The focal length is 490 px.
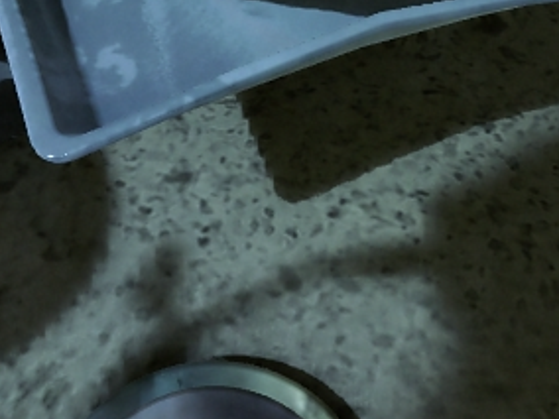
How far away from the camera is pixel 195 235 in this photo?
0.15 meters

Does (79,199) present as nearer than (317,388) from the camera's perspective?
No

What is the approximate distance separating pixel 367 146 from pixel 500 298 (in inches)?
2.56

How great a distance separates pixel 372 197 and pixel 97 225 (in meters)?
0.09

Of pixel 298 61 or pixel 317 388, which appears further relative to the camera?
pixel 317 388

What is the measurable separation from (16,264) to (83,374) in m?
0.04

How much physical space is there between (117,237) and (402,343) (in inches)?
3.65

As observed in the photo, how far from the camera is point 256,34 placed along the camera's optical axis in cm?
10.8

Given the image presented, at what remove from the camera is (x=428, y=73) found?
0.19 meters

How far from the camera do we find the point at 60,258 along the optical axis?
5.81 inches

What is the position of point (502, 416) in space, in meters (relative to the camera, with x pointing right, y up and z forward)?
(0.060, -0.056, 0.135)

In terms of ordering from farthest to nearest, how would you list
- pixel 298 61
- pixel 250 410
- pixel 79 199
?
pixel 79 199 > pixel 250 410 > pixel 298 61

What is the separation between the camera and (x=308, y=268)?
15.2 cm

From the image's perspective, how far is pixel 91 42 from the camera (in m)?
0.10

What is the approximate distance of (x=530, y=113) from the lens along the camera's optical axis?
18.7 cm

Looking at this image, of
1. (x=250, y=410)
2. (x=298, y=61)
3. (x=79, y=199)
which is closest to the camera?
(x=298, y=61)

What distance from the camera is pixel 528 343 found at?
0.15 m

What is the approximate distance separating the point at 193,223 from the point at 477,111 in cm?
11.1

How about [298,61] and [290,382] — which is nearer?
[298,61]

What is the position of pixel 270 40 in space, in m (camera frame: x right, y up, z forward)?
(-0.002, 0.036, 0.108)

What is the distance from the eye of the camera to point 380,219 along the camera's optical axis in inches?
6.38

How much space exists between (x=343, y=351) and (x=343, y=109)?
0.09m

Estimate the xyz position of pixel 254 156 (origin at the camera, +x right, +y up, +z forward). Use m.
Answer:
(-0.009, 0.018, 0.171)
